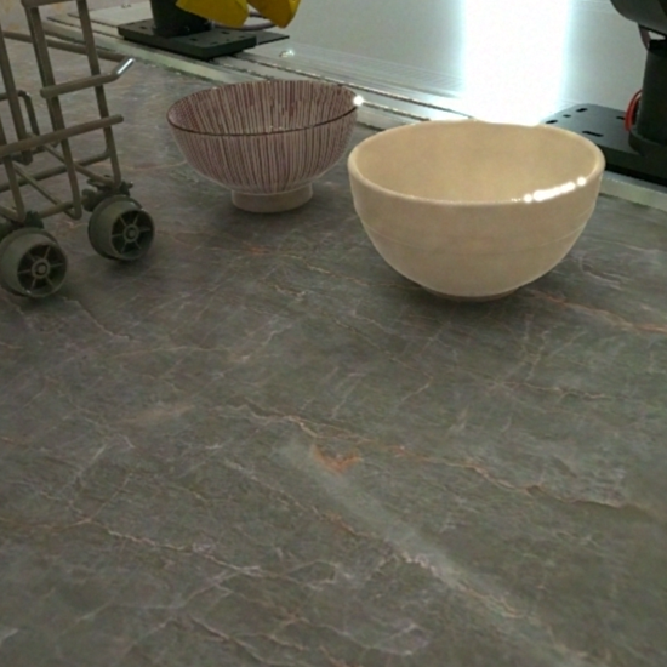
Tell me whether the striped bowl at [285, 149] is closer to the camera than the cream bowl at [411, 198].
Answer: No
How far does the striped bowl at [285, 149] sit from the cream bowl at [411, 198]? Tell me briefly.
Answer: About 12.8 cm apart.
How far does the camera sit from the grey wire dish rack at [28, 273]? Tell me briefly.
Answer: It's 39.3 cm away.
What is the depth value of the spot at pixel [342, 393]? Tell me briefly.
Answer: Close to 32.1 cm.
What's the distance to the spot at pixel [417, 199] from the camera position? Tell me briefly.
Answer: 32.3 cm.
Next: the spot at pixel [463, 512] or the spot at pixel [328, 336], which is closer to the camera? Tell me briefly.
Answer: It looks like the spot at pixel [463, 512] is nearer.
